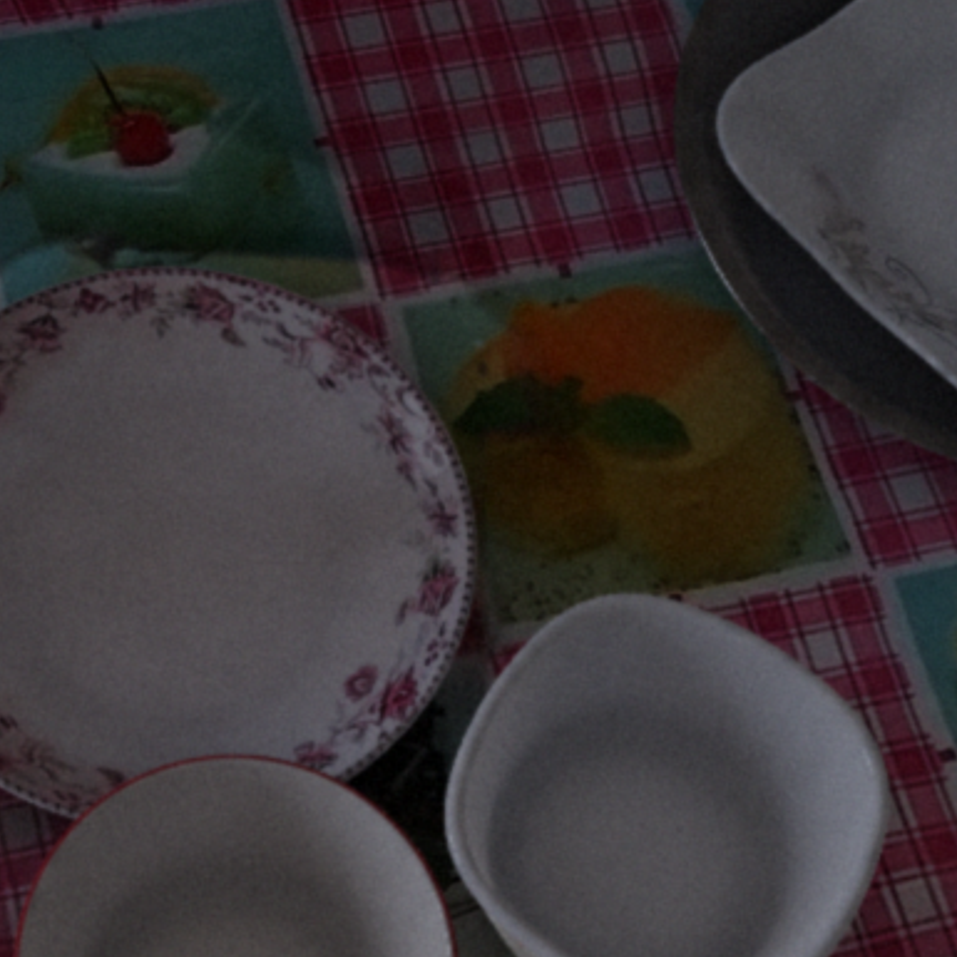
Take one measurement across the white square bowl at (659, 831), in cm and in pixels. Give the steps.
True span ≈ 11.2 cm
Edge pixels: (472, 720), (855, 912)
Span in pixels = sqrt((855 - 472)^2 + (912 - 720)^2) = 428 px
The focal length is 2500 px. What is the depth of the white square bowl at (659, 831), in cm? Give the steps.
Depth = focal length * true span / span in pixels = 2500 * 11.2 / 428 = 65.4 cm
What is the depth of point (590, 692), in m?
0.72
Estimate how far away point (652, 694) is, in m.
0.72
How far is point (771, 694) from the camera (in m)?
0.70
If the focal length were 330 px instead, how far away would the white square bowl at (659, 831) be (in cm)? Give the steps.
Depth = focal length * true span / span in pixels = 330 * 11.2 / 428 = 8.6 cm
